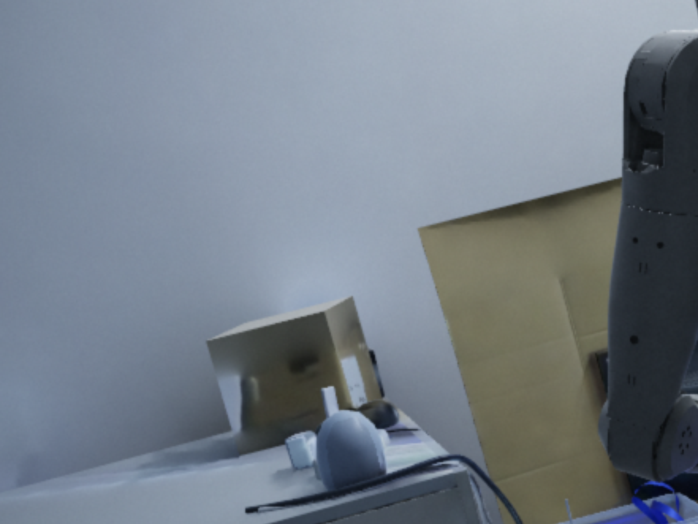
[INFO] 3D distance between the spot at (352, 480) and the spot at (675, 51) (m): 0.7
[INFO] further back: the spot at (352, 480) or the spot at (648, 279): spot at (352, 480)
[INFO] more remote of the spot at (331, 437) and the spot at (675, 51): spot at (331, 437)
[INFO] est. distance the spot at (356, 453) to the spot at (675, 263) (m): 0.5
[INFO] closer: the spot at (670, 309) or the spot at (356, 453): spot at (670, 309)
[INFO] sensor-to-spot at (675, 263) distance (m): 1.2
